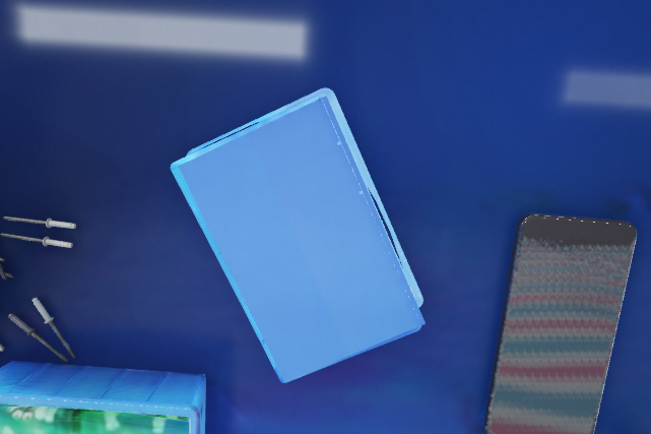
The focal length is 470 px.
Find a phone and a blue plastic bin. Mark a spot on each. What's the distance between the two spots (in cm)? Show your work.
Phone: at (557, 383), depth ≈ 29.8 cm
Blue plastic bin: at (287, 214), depth ≈ 24.5 cm
Gap across the image ≈ 19.9 cm
Depth gap = 29.8 − 24.5 = 5.3 cm
Distance = √(gap across the image² + depth gap²) = √(19.9² + 5.3²) = 20.6 cm
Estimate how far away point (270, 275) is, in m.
0.250
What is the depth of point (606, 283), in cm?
28.5
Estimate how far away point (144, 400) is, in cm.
27.3
